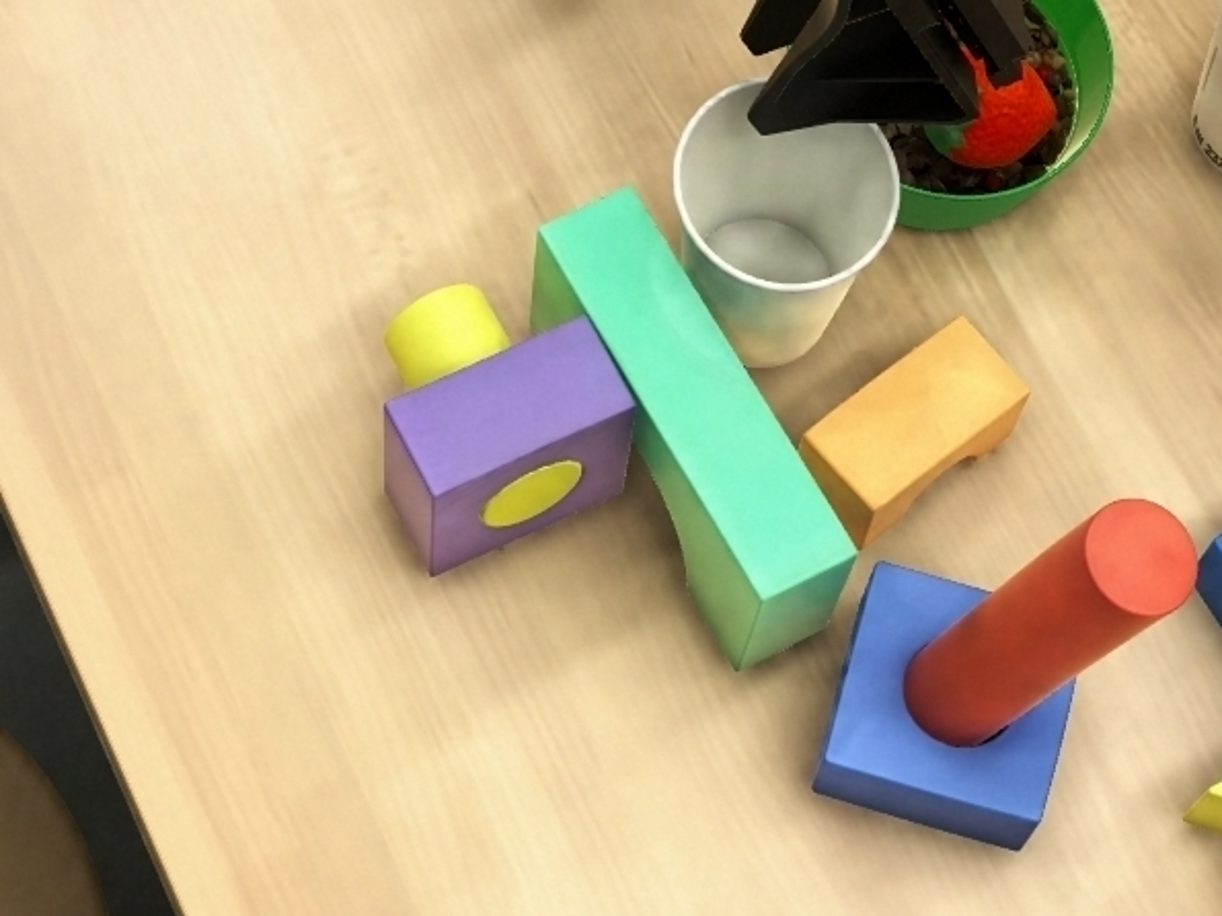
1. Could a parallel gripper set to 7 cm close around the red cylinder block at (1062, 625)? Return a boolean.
True
